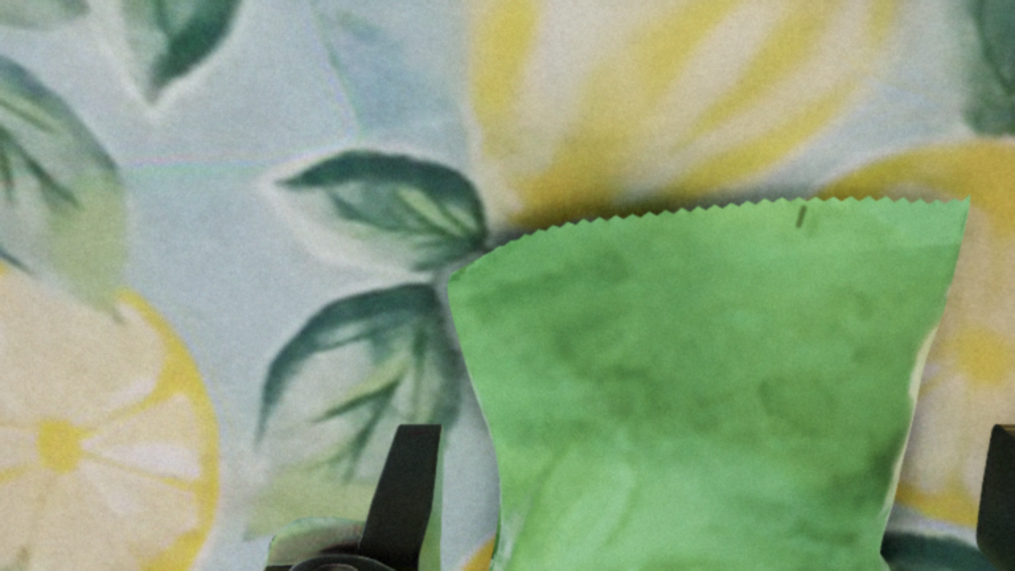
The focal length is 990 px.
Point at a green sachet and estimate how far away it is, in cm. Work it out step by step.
Location: (794, 394)
Edge pixels: (473, 388), (919, 382)
Span in pixels = √((919 - 473)² + (388 - 382)²) = 446 px
Actual span ≈ 7.8 cm
Distance = focal length × actual span / span in pixels = 990 × 7.8 / 446 = 17.3 cm
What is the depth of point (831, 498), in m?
0.172
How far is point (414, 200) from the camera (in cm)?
17.4
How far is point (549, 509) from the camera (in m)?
0.173
